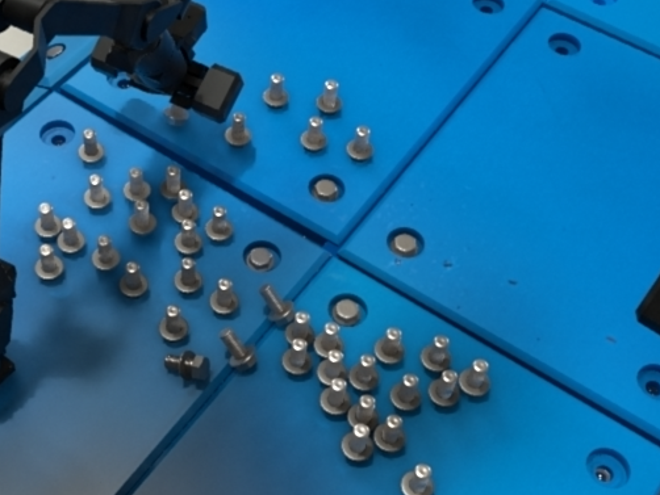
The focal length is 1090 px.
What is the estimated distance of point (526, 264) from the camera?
4.279 ft

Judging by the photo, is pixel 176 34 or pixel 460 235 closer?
pixel 176 34

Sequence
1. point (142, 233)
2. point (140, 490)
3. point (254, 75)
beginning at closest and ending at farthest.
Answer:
point (140, 490), point (142, 233), point (254, 75)

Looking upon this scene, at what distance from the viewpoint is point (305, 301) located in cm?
124.4

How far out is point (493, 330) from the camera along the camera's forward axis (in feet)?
4.085

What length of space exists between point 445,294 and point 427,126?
26.1 cm

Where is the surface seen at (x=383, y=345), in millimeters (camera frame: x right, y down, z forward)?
(57, 107, 1193)

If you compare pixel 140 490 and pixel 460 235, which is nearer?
pixel 140 490

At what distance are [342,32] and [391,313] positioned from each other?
46.3cm

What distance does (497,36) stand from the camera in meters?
1.535

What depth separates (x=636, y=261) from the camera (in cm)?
132.2

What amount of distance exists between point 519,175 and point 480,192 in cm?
6.0

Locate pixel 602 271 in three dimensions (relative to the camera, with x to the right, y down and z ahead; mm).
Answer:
(316, 27, 1309)

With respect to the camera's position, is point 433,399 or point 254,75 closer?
point 433,399

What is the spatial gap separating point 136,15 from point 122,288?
0.314 metres

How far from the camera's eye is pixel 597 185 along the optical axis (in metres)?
1.387

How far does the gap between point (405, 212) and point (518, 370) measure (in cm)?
24.1

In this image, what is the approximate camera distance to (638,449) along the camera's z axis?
1.175 metres

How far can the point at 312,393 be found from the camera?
1175mm

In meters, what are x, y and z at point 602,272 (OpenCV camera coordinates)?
(0.316, 0.029, 1.308)

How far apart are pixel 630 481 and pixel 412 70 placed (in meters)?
0.612

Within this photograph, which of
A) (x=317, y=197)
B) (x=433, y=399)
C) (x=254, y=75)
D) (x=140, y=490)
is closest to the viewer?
(x=140, y=490)

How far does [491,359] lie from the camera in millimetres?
1223
